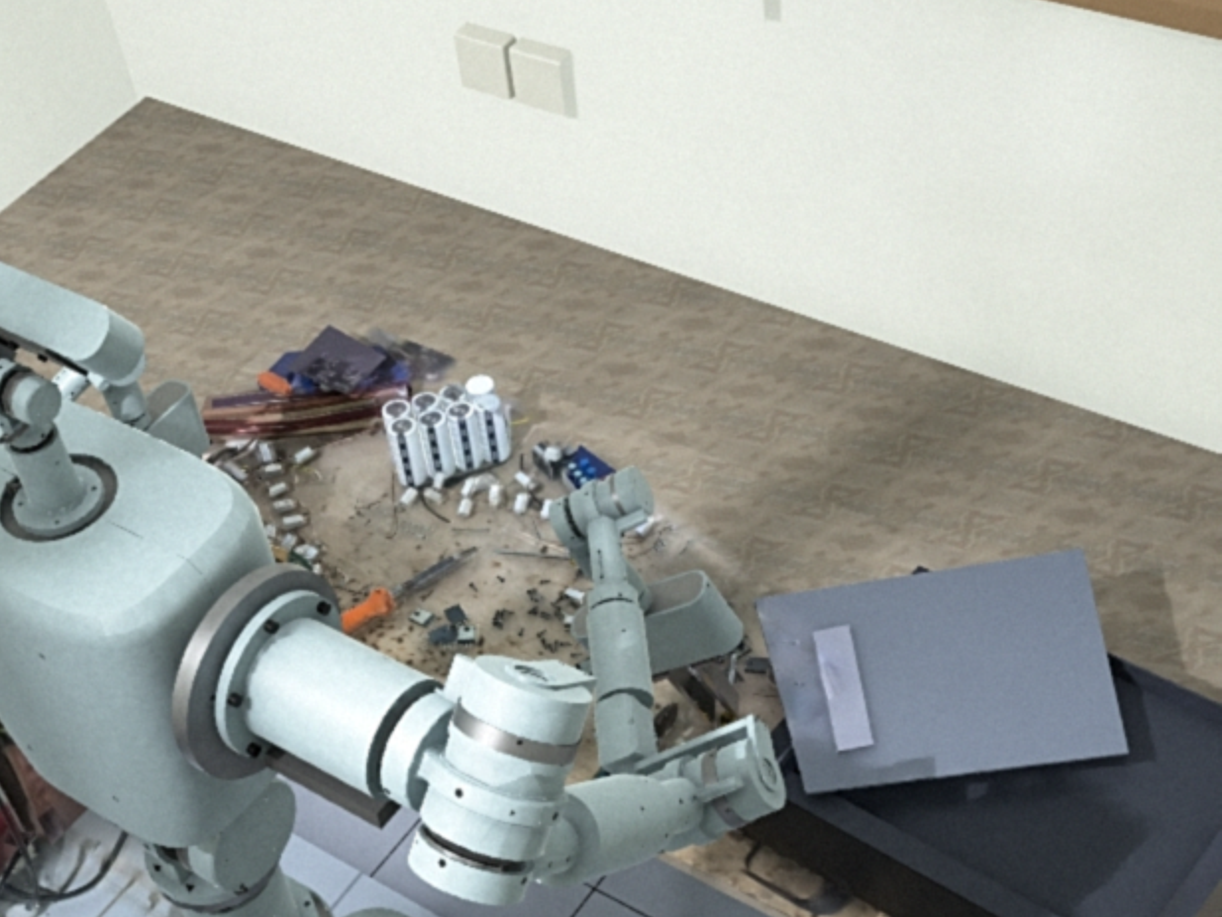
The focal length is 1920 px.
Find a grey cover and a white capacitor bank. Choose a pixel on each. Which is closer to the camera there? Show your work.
Grey cover: at (844, 650), depth ≈ 194.8 cm
White capacitor bank: at (420, 446), depth ≈ 236.0 cm
Compare the depths: 194.8 < 236.0
Closer: grey cover
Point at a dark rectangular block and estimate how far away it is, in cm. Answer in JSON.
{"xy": [331, 349], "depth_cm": 252.2}
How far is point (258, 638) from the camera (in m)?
1.36
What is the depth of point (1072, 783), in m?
1.86
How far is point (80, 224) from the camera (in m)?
2.88
